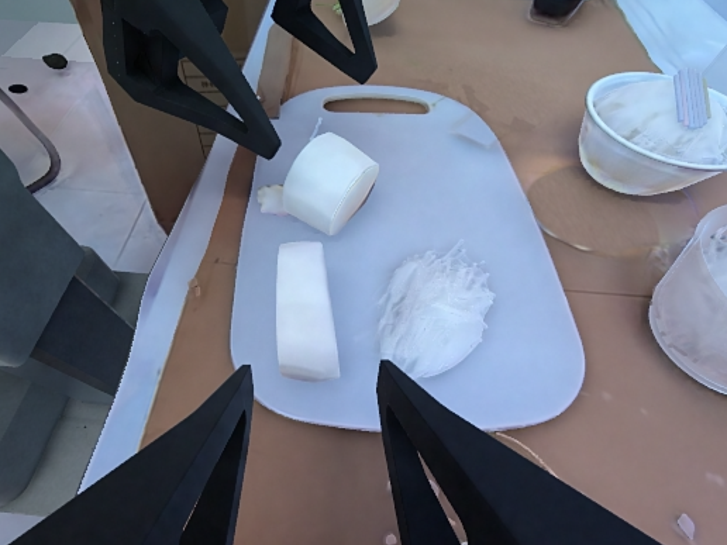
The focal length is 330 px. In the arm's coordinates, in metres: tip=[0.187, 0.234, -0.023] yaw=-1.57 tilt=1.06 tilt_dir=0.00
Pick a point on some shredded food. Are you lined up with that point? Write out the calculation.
Shredded food: pixel (660, 130)
Spot straight below the gripper: (313, 415)
Offset right in the picture ≈ 0.244 m
Offset up in the picture ≈ 0.183 m
Picture right, in the arm's axes = (cos(yaw), sin(yaw)) = (cos(-1.57), sin(-1.57)) = (0.001, -1.000)
Picture up, in the arm's axes = (-sin(yaw), cos(yaw)) = (1.000, 0.001)
Move = offset right × picture right + offset up × picture up = 0.244 × (0.001, -1.000) + 0.183 × (1.000, 0.001) = (0.183, -0.244) m
Goal = tip + move = (0.187, 0.234) + (0.183, -0.244) = (0.370, -0.010) m
Length of the move = √(0.183² + (-0.244)²) = 0.305 m
Lined up (within 0.02 m)? 0.305 ≥ 0.02, so no
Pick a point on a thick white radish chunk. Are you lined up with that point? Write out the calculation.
Thick white radish chunk: pixel (299, 330)
Spot straight below the gripper: (313, 415)
Offset right in the picture ≈ -0.007 m
Offset up in the picture ≈ 0.028 m
Picture right, in the arm's axes = (cos(yaw), sin(yaw)) = (cos(-1.57), sin(-1.57)) = (0.001, -1.000)
Picture up, in the arm's axes = (-sin(yaw), cos(yaw)) = (1.000, 0.001)
Move = offset right × picture right + offset up × picture up = -0.007 × (0.001, -1.000) + 0.028 × (1.000, 0.001) = (0.028, 0.007) m
Goal = tip + move = (0.187, 0.234) + (0.028, 0.007) = (0.215, 0.241) m
Length of the move = √(0.028² + 0.007²) = 0.029 m
Lined up (within 0.02 m)? 0.029 ≥ 0.02, so no
